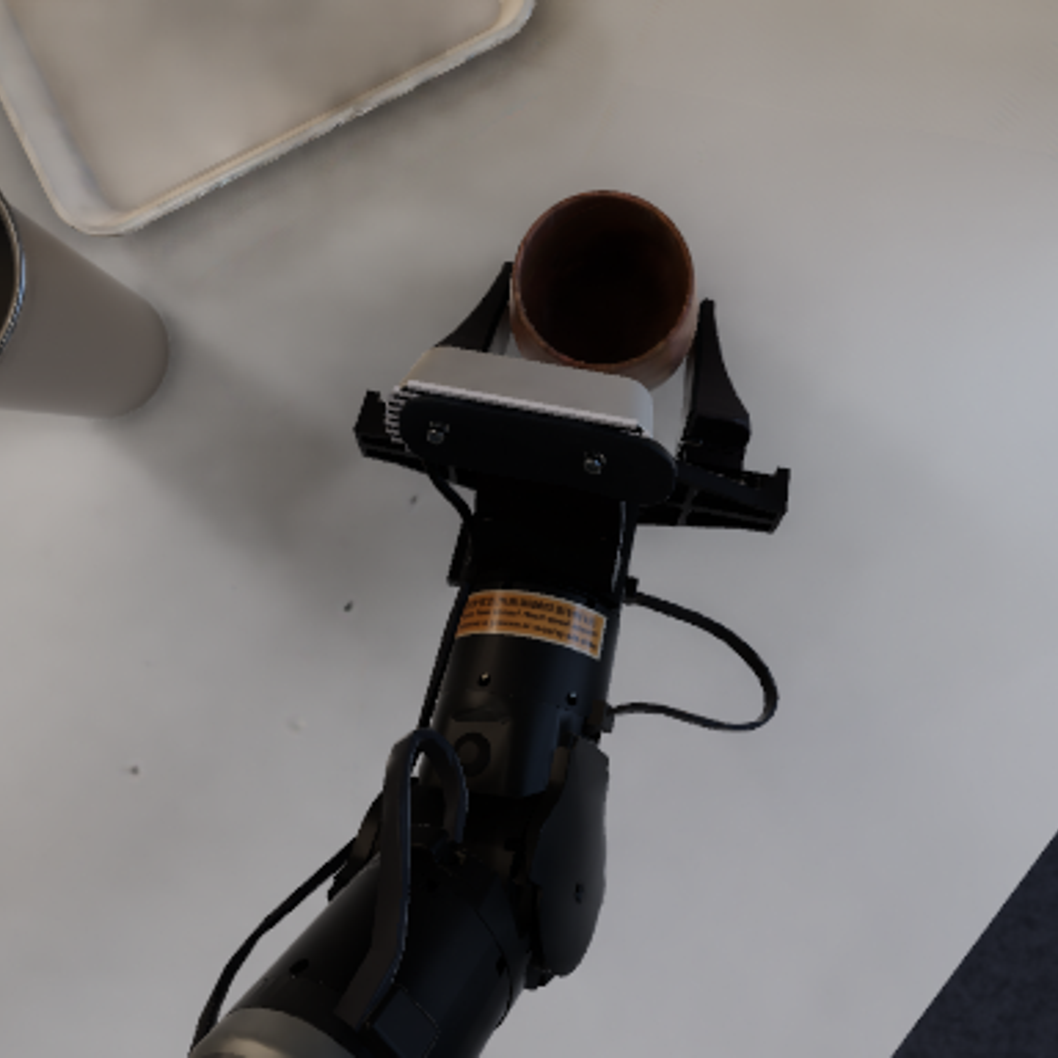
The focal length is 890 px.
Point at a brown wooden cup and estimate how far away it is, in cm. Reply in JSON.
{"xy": [585, 290], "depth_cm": 39.1}
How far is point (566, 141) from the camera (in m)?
0.407
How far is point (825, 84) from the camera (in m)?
0.405
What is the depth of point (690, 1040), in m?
0.402
